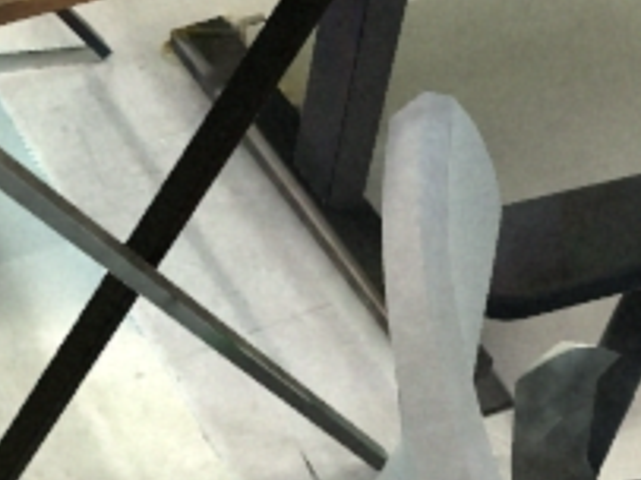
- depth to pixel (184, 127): 199 centimeters.
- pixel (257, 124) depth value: 194 centimeters.
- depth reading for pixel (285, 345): 179 centimeters.
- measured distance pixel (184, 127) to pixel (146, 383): 38 centimeters.
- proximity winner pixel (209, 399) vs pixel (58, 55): Pixel (209, 399).
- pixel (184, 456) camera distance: 168 centimeters.
